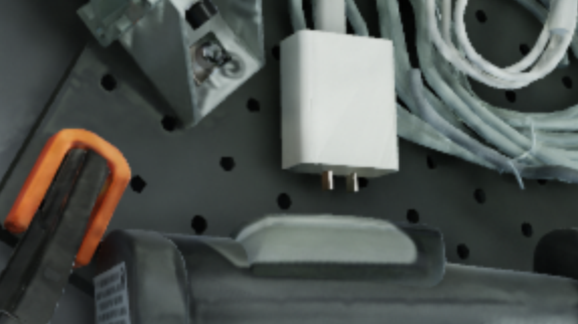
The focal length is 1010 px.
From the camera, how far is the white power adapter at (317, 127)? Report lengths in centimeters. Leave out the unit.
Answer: 35.1
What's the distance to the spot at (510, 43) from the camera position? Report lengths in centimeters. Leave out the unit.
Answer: 44.4
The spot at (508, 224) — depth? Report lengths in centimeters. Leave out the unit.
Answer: 41.6
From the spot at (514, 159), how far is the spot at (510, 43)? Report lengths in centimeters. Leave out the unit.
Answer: 6.7
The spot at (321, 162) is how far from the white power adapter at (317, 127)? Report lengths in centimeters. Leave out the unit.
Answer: 1.2
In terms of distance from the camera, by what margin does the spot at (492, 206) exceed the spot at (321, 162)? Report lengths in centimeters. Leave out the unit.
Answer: 6.5
